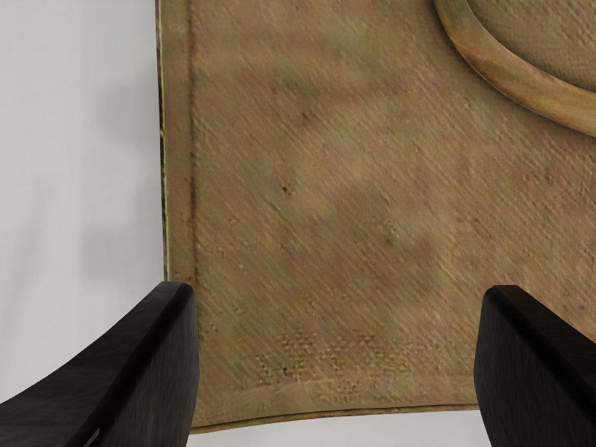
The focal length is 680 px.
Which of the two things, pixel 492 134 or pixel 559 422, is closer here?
pixel 559 422

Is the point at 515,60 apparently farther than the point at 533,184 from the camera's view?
No

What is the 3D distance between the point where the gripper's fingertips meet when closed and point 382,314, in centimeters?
16.6

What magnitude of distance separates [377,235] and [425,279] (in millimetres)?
28

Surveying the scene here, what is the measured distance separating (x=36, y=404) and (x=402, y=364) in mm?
225

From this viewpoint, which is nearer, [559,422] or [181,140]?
[559,422]

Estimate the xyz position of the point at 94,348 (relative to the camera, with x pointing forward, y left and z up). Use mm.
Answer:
(95, 28, -17)

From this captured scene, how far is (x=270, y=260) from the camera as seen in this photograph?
279 mm

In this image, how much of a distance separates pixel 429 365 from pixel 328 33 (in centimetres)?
14.6

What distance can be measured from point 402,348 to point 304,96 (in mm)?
114

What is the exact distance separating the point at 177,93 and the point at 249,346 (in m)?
0.105

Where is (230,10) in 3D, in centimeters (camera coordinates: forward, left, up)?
(27.4, 2.7, 8.6)

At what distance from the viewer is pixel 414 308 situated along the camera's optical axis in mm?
290

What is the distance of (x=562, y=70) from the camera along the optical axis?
0.282 m

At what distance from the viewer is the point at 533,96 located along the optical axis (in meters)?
0.269

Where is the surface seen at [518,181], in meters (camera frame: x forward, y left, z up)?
(0.289, -0.094, 0.018)

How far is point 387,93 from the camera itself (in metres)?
0.285

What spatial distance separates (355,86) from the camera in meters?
0.284

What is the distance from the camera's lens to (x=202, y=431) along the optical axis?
266mm

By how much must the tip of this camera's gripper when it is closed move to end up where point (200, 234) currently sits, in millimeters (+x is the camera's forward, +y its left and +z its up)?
(146, 46, 15)

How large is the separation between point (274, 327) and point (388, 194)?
74 mm

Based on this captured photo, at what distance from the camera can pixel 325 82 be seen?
28.2 cm

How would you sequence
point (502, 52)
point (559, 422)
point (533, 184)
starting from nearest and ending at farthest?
point (559, 422), point (502, 52), point (533, 184)

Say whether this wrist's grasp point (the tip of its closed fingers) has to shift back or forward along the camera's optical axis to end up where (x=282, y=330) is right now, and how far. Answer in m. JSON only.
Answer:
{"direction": "forward", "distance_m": 0.153}

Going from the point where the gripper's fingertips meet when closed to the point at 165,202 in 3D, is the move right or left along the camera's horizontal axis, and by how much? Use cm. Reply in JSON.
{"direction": "left", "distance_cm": 5.9}

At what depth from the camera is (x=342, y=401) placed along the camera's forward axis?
0.283m

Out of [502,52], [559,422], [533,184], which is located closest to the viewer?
[559,422]
